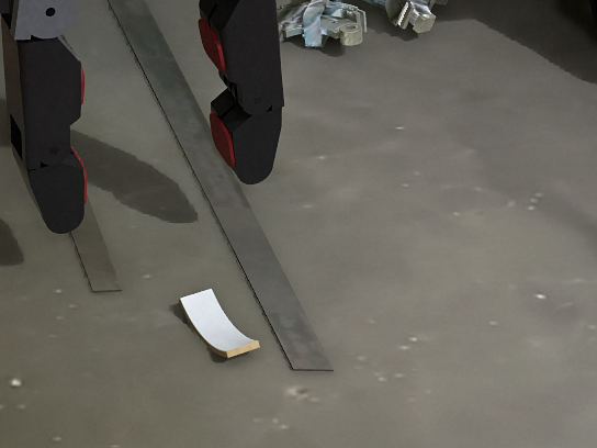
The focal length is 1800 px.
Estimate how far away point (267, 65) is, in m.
1.114
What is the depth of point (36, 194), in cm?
110.5
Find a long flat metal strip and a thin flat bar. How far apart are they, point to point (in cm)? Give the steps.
Long flat metal strip: at (313, 355), depth ≈ 111.6 cm
Thin flat bar: at (105, 273), depth ≈ 117.1 cm
Gap across the image ≈ 14.2 cm
Depth gap = 117.1 - 111.6 = 5.5 cm
Total distance = sqrt(gap across the image^2 + depth gap^2) = sqrt(14.2^2 + 5.5^2) = 15.2 cm
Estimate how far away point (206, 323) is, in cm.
113.2
